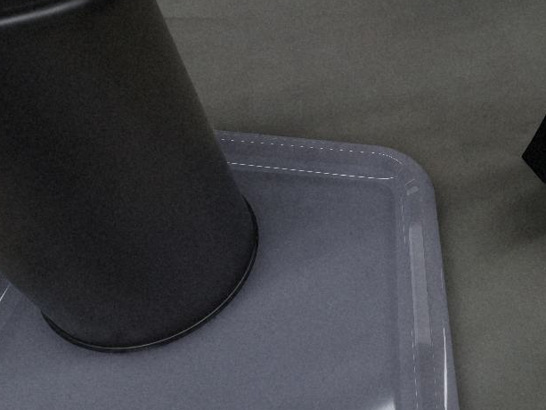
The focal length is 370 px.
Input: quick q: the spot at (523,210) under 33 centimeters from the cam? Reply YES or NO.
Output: YES.
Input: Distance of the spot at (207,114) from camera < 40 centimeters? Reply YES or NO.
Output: YES.
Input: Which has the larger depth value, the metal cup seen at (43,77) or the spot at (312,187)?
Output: The spot at (312,187) is deeper.
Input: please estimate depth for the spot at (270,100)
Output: It's 24.8 centimeters away.
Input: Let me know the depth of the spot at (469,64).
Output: The spot at (469,64) sits about 25.8 centimeters away.
